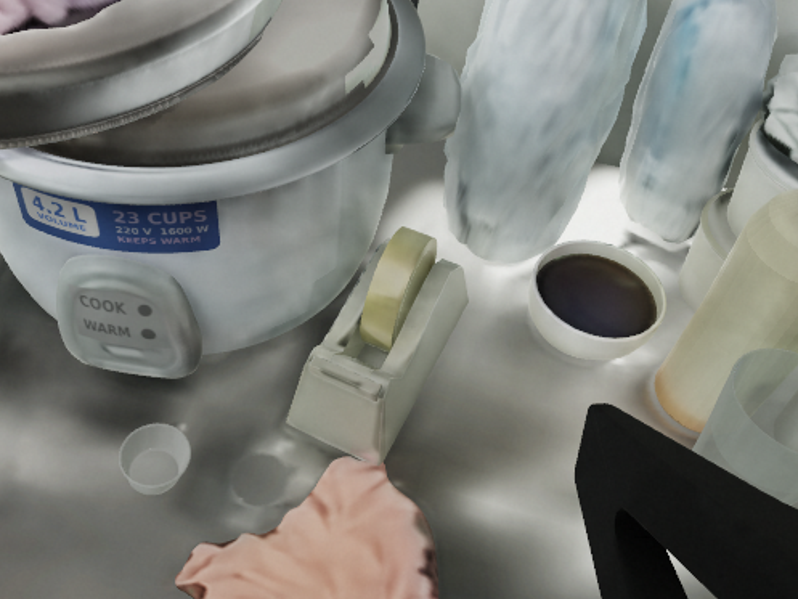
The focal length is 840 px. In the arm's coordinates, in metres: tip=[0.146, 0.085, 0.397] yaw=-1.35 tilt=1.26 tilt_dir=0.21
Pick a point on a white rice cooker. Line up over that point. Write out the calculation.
White rice cooker: at (206, 227)
Spot straight below the gripper: below the picture
Gap right in the picture ~ -0.047 m
Gap up in the picture ~ 0.318 m
Picture right, in the arm's axes = (cos(yaw), sin(yaw)) = (cos(-1.35), sin(-1.35)) = (0.219, -0.976)
Picture up, in the arm's axes = (-sin(yaw), cos(yaw)) = (0.976, 0.219)
Move = gap right * picture right + gap up * picture up = -0.047 * (0.219, -0.976) + 0.318 * (0.976, 0.219) = (0.300, 0.116) m
New position = tip + move = (0.146, 0.085) + (0.300, 0.116) = (0.446, 0.201) m
Distance to move = sqrt(0.300**2 + 0.116**2) = 0.322 m
Lined up before the move (within 0.02 m)? 0.322 >= 0.02, so no
